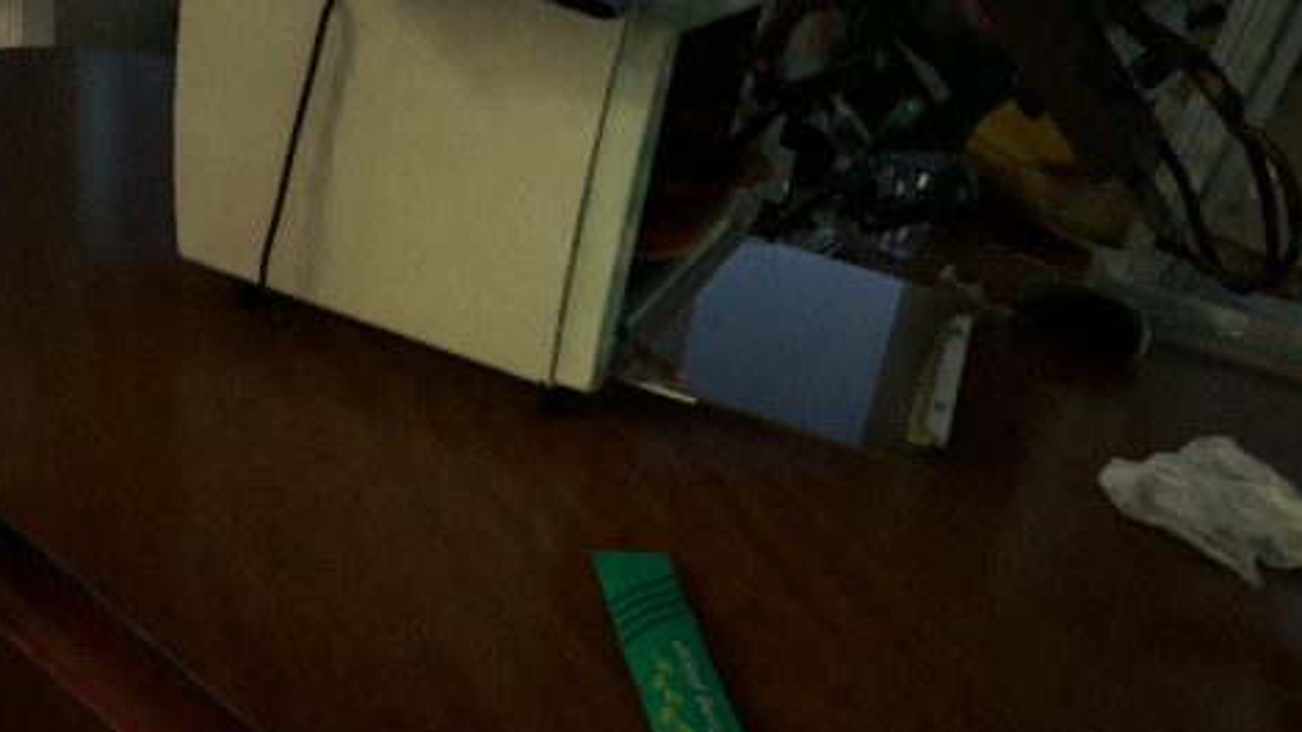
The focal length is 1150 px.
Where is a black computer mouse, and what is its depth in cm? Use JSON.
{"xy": [1087, 321], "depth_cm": 84.2}
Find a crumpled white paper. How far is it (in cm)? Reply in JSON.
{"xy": [1220, 517], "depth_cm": 63.8}
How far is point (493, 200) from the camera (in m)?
0.513
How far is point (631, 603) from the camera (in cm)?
44.9
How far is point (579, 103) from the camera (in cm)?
48.9
